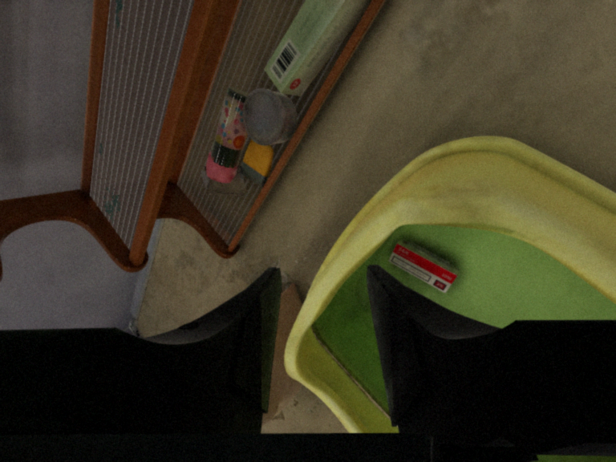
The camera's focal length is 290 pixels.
(1) Which lies at a shorter distance from the camera: point <392, 66> or point <339, 220>?
(1) point <392, 66>
(2) point <339, 220>
Solution: 1
(2) Compute the norm of the vector from point <338, 124> to the grey round container seen at <285, 99>.
(1) 6.8 centimeters
(2) 13.3 centimeters
Solution: 1
(3) Say the depth of the bottle seen at <235, 134>.
(1) 37.0 centimeters
(2) 18.1 centimeters
Solution: 1
(4) How far from the camera would you say the grey round container seen at <285, 99> is?
(1) 16.0 centimeters
(2) 71.5 centimeters
(3) 33.8 centimeters
(4) 7.6 centimeters
Solution: 3
(5) From this vantage point, how far off is point <476, 326>?
(1) 4.0 centimeters
(2) 7.1 centimeters
(3) 2.3 centimeters
Solution: 2
(6) Straight-line distance, the bottle seen at <235, 134> to point <339, 220>?
(1) 17.4 centimeters
(2) 10.3 centimeters
Solution: 1
